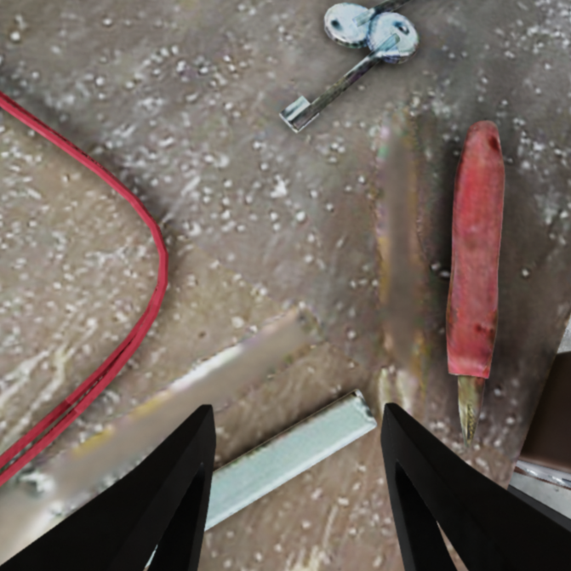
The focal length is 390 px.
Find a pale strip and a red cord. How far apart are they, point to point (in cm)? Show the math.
Pale strip: at (312, 431), depth ~ 15.0 cm
Red cord: at (124, 353), depth ~ 14.6 cm
Offset across the image ~ 7.7 cm
Depth offset = 15.0 - 14.6 = 0.4 cm
Straight-line distance = sqrt(offset across the image**2 + depth offset**2) = sqrt(7.7**2 + 0.4**2) = 7.7 cm
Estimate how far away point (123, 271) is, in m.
0.16
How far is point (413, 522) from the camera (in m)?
0.09
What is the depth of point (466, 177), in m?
0.17
